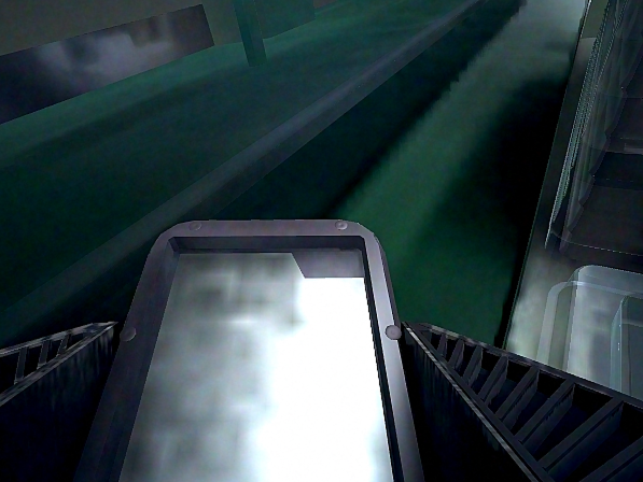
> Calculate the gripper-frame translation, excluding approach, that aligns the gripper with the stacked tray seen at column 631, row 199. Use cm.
16 to the right / 3 up
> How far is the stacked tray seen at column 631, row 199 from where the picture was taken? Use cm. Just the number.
15
